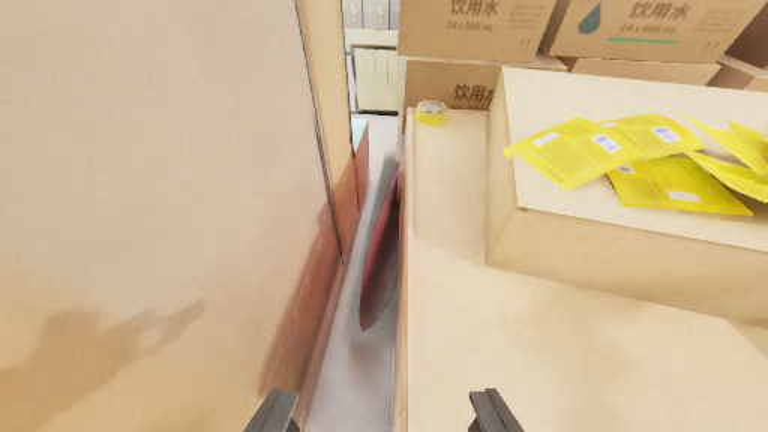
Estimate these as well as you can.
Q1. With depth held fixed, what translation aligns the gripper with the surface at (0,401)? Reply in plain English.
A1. Move 28.5 centimeters left and 5.8 centimeters down.

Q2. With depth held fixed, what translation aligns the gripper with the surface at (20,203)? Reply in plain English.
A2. Move 26.9 centimeters left and 8.8 centimeters up.

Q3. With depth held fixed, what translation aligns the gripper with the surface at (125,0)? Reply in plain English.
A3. Move 24.3 centimeters left and 27.5 centimeters up.

